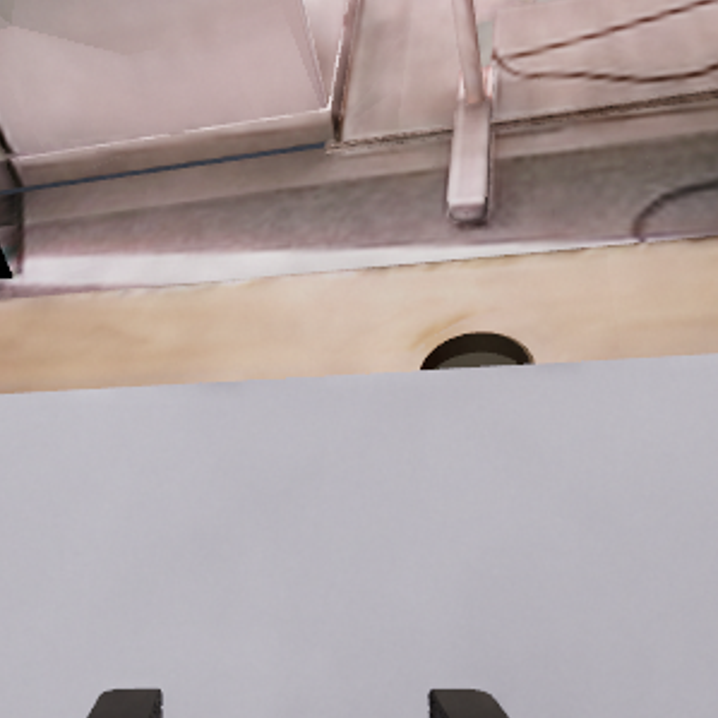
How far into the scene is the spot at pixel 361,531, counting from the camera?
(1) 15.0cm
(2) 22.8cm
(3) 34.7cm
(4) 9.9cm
3
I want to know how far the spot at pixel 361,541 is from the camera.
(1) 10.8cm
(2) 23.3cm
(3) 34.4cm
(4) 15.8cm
3
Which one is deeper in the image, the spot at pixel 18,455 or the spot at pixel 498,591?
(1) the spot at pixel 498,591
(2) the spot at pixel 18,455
2
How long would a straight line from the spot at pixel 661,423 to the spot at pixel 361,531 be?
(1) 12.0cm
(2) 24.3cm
1
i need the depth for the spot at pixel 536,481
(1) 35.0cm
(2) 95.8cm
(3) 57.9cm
1
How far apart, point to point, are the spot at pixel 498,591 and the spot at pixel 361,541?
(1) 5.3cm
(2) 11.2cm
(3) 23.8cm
1
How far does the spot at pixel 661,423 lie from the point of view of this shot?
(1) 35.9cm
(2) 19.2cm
1
